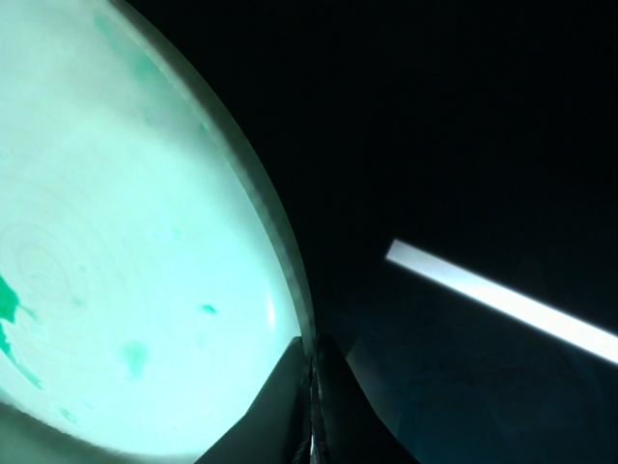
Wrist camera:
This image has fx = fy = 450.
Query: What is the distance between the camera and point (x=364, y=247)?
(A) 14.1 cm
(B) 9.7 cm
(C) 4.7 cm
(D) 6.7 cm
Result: B
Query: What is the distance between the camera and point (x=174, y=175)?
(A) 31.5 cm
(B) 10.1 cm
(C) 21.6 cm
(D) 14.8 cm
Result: B
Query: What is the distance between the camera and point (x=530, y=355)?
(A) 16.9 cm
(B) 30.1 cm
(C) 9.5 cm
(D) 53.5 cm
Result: C
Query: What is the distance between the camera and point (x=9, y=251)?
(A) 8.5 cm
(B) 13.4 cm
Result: B
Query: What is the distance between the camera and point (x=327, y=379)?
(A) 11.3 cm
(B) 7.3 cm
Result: B
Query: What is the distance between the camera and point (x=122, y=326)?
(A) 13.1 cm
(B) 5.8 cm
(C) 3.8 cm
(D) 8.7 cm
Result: A
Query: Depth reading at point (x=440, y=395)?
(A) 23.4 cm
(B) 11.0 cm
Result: B
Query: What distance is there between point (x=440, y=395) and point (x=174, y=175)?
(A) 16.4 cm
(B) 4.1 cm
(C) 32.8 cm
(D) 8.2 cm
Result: D
